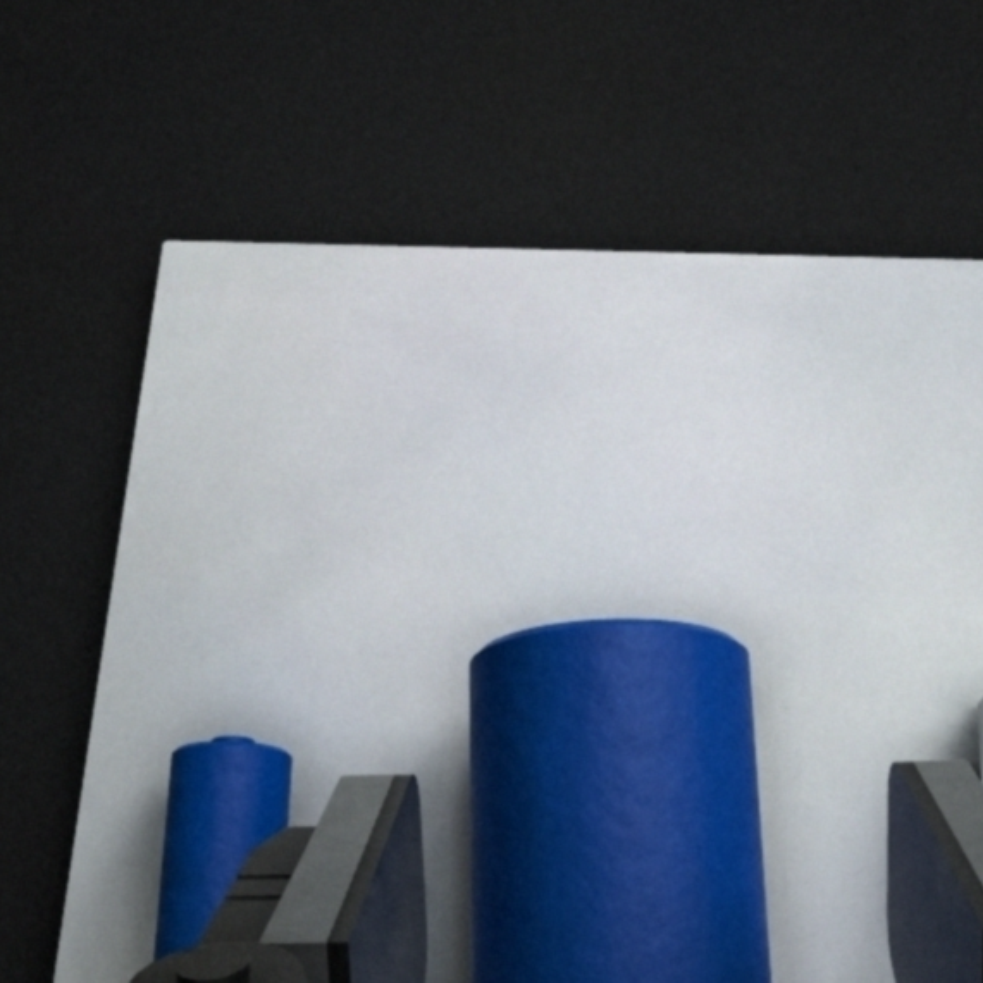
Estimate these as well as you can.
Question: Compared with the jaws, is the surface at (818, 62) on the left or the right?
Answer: Right.

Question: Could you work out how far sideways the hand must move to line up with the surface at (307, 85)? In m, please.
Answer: Left 0.05 meters.

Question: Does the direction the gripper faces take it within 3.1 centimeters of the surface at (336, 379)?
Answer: No.

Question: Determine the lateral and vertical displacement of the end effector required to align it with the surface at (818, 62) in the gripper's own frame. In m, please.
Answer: Right 0.03 meters, up 0.08 meters.

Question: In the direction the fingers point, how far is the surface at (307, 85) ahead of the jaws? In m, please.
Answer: About 0.11 meters.

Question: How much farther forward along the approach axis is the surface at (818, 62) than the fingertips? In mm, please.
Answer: About 111 millimeters.

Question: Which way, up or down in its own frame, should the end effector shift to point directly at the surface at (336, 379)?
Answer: Up.

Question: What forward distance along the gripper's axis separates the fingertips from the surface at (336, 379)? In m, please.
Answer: About 0.08 meters.

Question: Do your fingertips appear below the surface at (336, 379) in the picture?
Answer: Yes.

